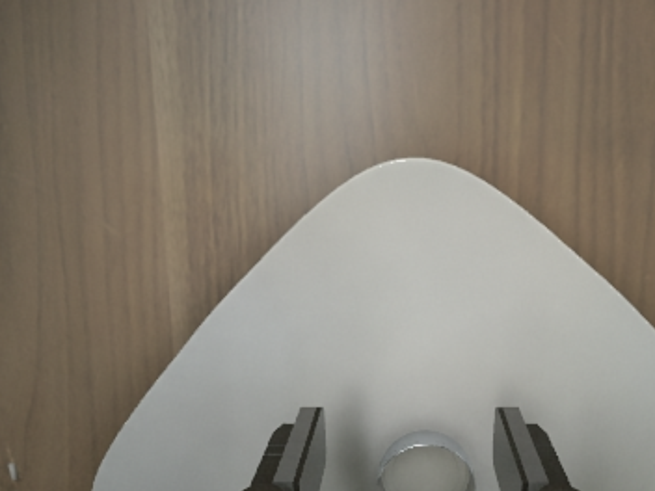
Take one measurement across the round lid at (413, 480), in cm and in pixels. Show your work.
True size ≈ 4.0 cm
Endpoints: (378, 480), (474, 480)
Size in the image = 474 − 378 = 96 px
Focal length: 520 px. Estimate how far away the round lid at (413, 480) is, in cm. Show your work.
Distance from the camera = focal length × true size / size in the image = 520 × 4.0 / 96 = 21.7 cm
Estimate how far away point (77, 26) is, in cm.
18.9
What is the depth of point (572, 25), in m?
0.188
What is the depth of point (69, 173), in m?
0.199
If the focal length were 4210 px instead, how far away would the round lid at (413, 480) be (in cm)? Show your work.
Distance from the camera = focal length × true size / size in the image = 4210 × 4.0 / 96 = 175.4 cm
